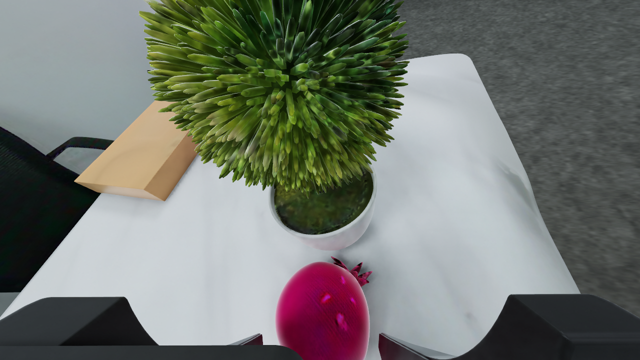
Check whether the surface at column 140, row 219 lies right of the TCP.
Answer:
Nope.
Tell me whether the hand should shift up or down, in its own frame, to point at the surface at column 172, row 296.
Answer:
Move down.
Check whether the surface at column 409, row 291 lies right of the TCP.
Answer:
Yep.
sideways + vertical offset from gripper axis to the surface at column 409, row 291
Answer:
The gripper should go 8.3 centimetres to the right and 1.4 centimetres down.
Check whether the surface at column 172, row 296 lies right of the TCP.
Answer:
Nope.
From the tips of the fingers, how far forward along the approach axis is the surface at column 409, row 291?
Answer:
Around 5.9 centimetres to go.
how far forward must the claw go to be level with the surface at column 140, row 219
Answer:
19.3 centimetres more.
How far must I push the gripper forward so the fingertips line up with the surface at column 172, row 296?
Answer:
Still 9.8 centimetres.
